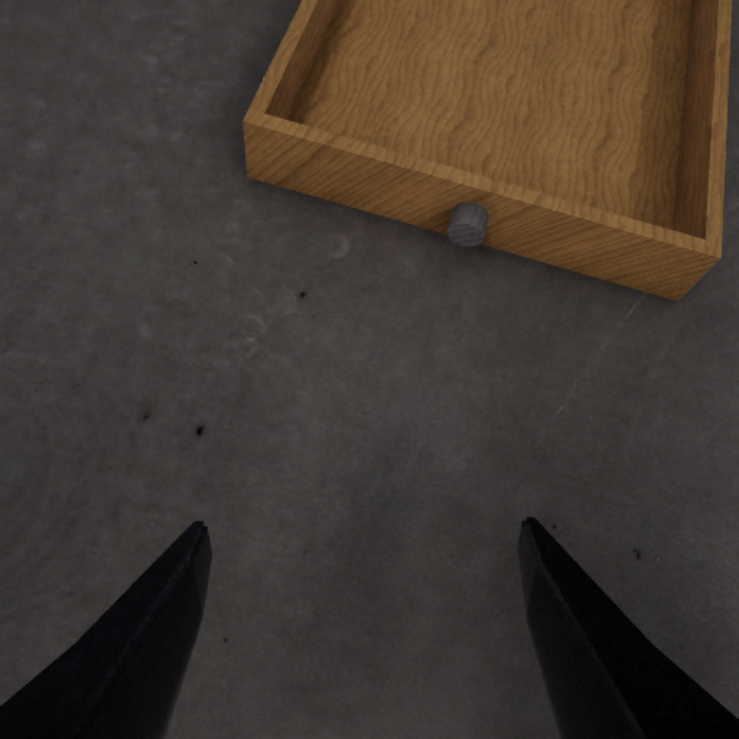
Give the lateral move that would center the gripper on the point at <214, 404>. [mm] Answer: 67 millimeters to the left
In this wrist-cam shot, is the point at <474, 23> on the left or the right side of the fingers? Answer: Right
Must the jaws be moved left so they line up with the point at <474, 567>? Answer: No
Advance the TCP 53 millimeters along its approach direction: would it remain short of the point at <474, 567>? Answer: Yes
Depth reading at the point at <474, 23>, in mm? Answer: 417 millimeters
